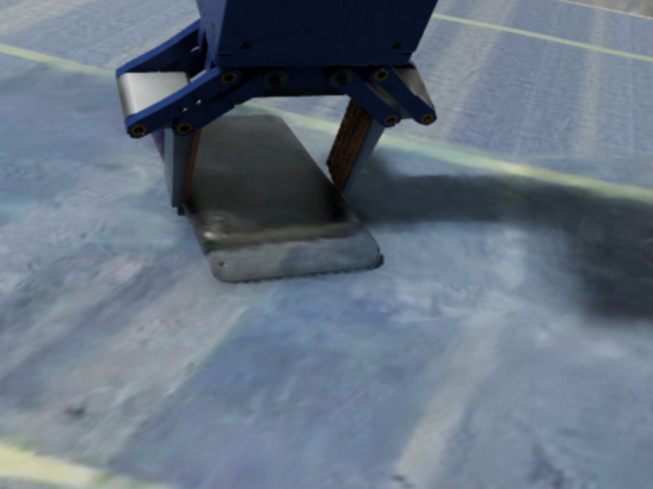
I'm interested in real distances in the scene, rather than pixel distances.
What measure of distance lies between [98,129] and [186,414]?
236 mm

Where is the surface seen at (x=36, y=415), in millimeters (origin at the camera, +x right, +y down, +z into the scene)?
(-95, 56, 279)

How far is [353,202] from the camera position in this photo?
1.420ft

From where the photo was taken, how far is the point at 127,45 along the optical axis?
0.595 metres

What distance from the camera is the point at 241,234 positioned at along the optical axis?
0.373 metres

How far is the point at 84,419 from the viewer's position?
0.280 m

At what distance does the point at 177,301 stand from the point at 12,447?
9.5cm

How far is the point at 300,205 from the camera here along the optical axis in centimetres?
40.2

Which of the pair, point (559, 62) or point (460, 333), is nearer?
point (460, 333)

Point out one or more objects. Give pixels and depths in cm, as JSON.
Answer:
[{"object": "smartphone", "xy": [252, 162], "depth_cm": 43.6}]

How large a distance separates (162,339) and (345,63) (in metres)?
0.128

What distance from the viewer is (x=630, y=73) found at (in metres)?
0.682

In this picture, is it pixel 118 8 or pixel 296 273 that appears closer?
pixel 296 273

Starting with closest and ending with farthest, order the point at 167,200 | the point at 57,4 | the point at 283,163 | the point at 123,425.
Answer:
the point at 123,425 → the point at 167,200 → the point at 283,163 → the point at 57,4

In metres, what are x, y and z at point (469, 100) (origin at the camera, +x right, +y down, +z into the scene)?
(0.100, -0.100, 0.582)

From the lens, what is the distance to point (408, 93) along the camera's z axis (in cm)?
36.4

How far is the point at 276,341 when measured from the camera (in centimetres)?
32.6

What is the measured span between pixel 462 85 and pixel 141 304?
0.350 m
